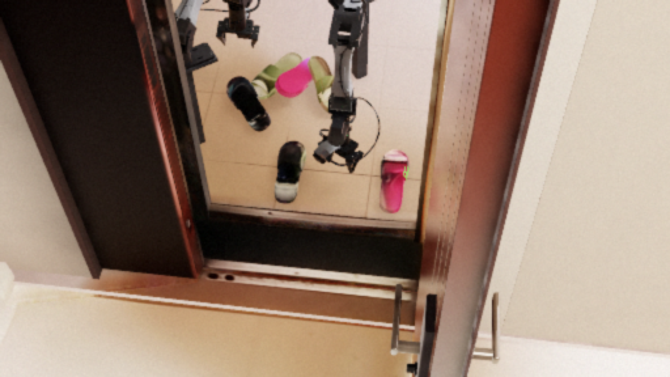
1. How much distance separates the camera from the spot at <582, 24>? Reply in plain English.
The depth is 1.81 m.
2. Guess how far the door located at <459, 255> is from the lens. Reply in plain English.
About 1.33 m.
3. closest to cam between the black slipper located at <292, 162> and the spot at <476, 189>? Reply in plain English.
That's the spot at <476, 189>.
